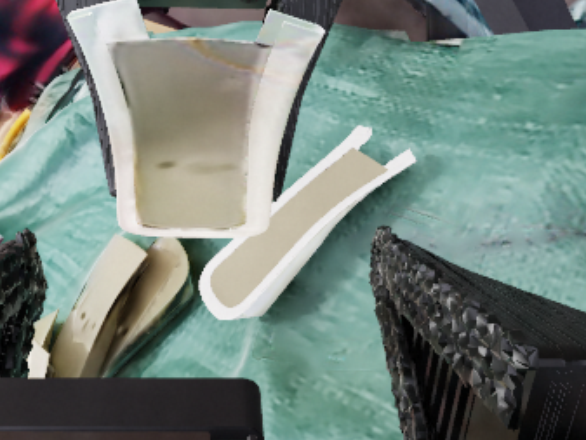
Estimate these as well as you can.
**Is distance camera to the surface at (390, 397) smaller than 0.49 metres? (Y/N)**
Y

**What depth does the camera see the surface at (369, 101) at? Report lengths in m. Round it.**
0.41 metres

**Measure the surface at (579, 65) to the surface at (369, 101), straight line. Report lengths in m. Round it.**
0.11 metres

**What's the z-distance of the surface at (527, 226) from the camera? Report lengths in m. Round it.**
0.32 metres

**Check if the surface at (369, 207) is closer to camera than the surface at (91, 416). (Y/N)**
N

